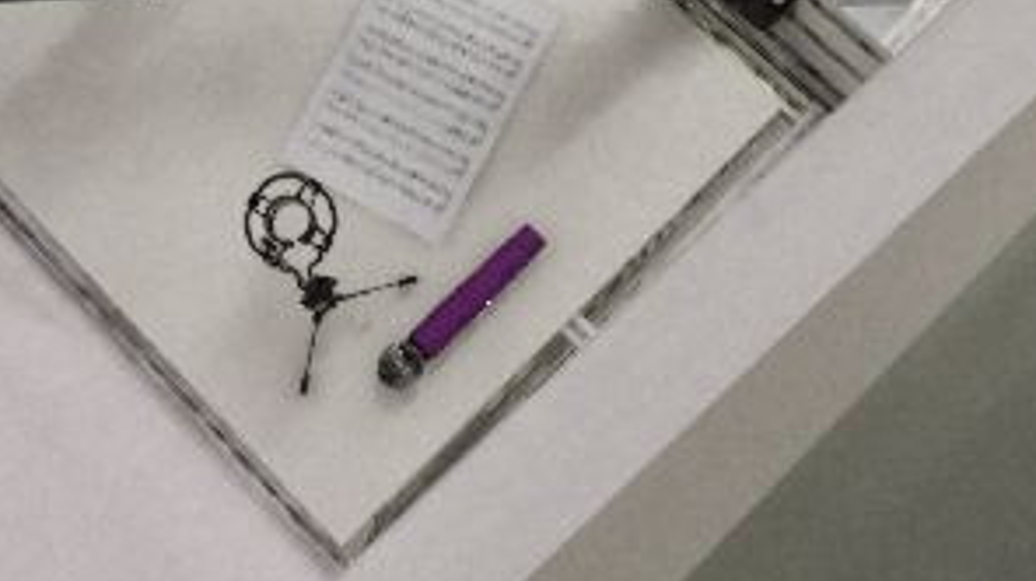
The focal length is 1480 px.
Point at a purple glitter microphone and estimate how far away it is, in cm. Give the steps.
Location: (449, 313)
Opposite edges: (382, 384), (535, 231)
Apparent size = sqrt((535 - 382)**2 + (384 - 231)**2) = 216 px
Real size ~ 24.0 cm
Distance from the camera = focal length * real size / apparent size = 1480 * 24.0 / 216 = 164.4 cm
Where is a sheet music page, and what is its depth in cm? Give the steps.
Location: (421, 99)
Opposite edges: (340, 47), (500, 132)
Apparent size = sqrt((500 - 340)**2 + (132 - 47)**2) = 181 px
Real size ~ 21.0 cm
Distance from the camera = focal length * real size / apparent size = 1480 * 21.0 / 181 = 171.7 cm
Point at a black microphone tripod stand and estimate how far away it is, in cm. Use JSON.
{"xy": [323, 299], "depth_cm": 150.1}
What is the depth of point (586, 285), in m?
1.663
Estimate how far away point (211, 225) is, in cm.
172.0
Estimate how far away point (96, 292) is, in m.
1.743
